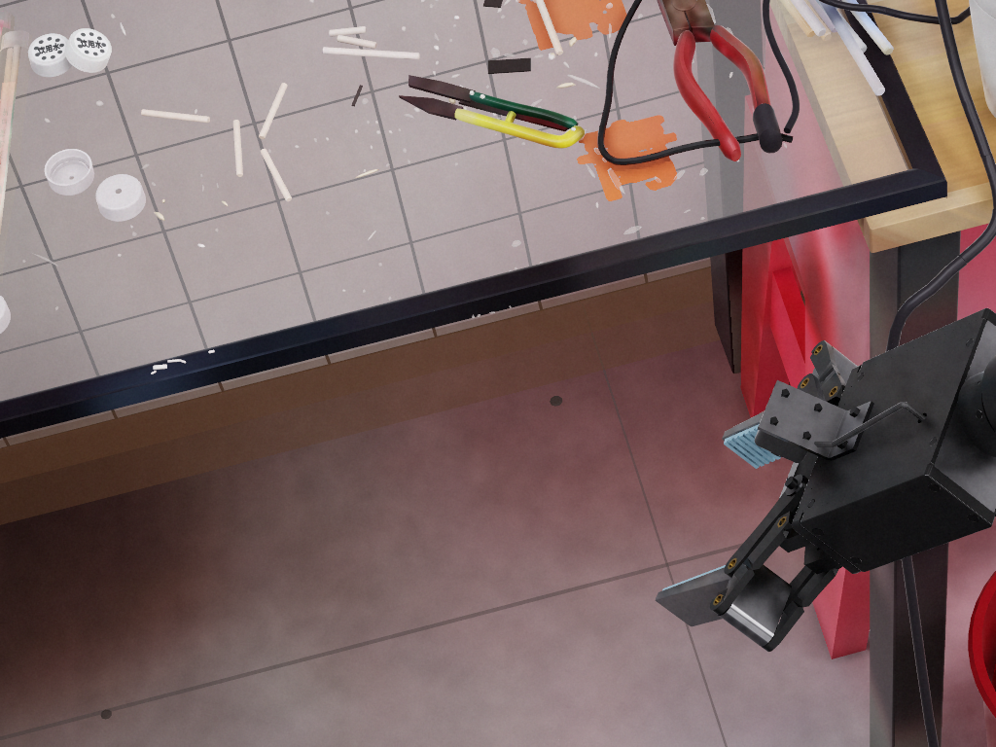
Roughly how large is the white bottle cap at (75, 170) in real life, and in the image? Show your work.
True size ≈ 3.1 cm
Endpoints: (46, 178), (92, 166)
Size in pixels = √((92 - 46)² + (178 - 166)²) = 48 px
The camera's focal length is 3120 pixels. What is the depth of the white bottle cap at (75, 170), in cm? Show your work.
Depth = focal length · true size / size in pixels = 3120 · 3.1 / 48 = 201.5 cm
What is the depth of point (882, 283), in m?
2.02
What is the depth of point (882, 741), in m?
2.50
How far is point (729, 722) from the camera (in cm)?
261.0
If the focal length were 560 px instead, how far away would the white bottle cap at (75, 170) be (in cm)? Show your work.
Depth = focal length · true size / size in pixels = 560 · 3.1 / 48 = 36.2 cm
